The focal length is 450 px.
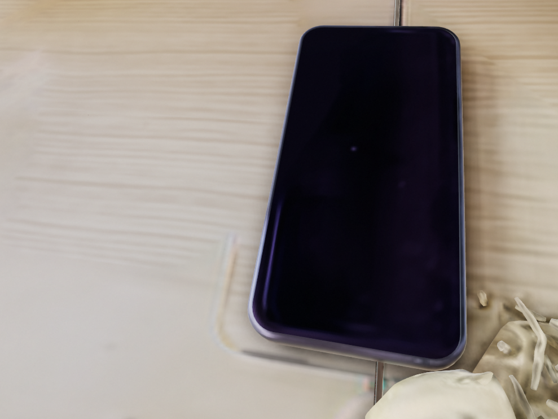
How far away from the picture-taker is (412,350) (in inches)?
5.91

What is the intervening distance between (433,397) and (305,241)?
0.065 m

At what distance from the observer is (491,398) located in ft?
0.413

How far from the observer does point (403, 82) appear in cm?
19.8

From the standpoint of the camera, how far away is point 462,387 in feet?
0.435

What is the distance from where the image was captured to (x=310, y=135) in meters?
0.191

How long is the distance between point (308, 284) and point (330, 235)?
0.067 ft

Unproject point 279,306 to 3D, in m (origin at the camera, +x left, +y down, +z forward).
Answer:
(0.000, 0.034, 0.161)

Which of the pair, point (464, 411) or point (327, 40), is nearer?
point (464, 411)

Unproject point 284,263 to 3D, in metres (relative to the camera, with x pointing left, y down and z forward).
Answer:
(-0.002, 0.020, 0.168)

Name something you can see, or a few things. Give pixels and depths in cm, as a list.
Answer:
- black phone (381, 96): 19.6 cm

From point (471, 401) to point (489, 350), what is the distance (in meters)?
0.036

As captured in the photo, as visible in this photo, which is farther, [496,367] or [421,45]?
[421,45]

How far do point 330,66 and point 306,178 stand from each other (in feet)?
0.197

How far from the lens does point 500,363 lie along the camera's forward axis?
15.4 cm

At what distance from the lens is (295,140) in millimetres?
191

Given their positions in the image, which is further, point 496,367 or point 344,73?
point 344,73

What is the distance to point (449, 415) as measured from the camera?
0.128 metres
